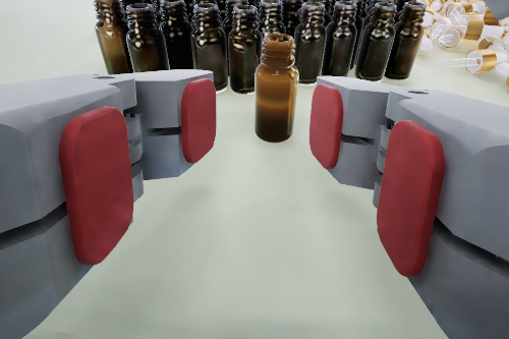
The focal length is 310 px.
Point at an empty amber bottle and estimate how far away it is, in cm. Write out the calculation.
Location: (273, 114)
Edges: (276, 33), (276, 142)
Span in pixels = 142 - 33 = 109 px
Actual span ≈ 5.9 cm
Distance = focal length × actual span / span in pixels = 310 × 5.9 / 109 = 16.8 cm
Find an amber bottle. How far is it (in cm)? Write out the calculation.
Location: (153, 59)
Edges: (126, 41), (163, 34)
Span in pixels = √((163 - 126)² + (41 - 34)²) = 38 px
Actual span ≈ 2.3 cm
Distance = focal length × actual span / span in pixels = 310 × 2.3 / 38 = 18.8 cm
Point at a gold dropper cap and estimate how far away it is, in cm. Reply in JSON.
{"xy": [493, 59], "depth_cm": 26.7}
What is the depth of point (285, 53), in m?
0.151
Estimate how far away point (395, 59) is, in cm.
24.7
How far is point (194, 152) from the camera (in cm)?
11.5
